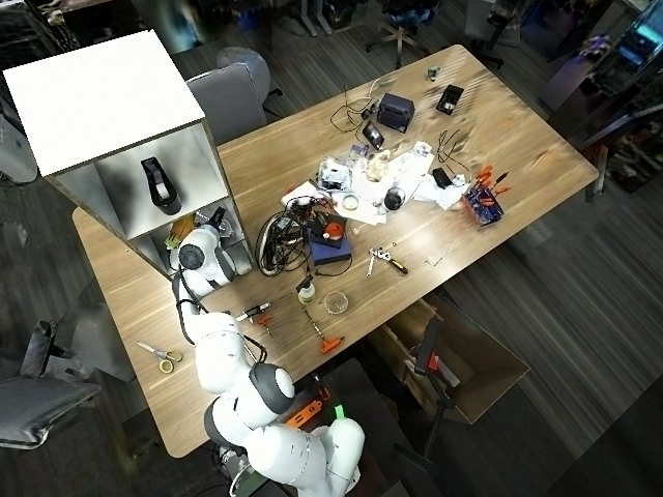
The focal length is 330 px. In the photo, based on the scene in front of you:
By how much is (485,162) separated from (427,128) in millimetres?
378

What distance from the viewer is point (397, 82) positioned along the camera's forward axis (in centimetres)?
205.9

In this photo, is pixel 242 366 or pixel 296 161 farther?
pixel 296 161

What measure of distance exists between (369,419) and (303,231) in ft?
2.791

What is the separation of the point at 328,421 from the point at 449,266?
883 mm

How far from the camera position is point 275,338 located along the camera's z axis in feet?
4.621

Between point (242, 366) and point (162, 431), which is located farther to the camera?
point (162, 431)

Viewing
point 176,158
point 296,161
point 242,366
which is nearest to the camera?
point 242,366

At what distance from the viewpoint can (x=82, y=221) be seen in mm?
1533

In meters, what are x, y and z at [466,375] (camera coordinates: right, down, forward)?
(0.852, 0.800, 2.095)

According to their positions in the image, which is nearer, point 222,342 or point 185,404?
point 222,342

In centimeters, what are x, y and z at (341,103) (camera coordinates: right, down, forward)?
(5.8, -85.5, 195.3)

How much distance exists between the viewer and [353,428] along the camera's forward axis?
0.892 m

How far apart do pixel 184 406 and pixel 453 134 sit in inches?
75.51

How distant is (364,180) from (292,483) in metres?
1.369

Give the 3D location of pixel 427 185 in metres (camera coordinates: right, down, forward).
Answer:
(0.512, -0.335, 1.776)

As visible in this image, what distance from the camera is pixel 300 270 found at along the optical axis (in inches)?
60.38

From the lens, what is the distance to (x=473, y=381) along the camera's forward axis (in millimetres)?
1989

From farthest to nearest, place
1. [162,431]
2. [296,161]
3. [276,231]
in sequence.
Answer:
1. [296,161]
2. [276,231]
3. [162,431]

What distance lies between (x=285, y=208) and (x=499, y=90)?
160.8 cm

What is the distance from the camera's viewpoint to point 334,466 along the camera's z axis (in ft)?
2.763

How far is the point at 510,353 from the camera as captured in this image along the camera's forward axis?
166.0 cm

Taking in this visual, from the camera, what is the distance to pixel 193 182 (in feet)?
3.157
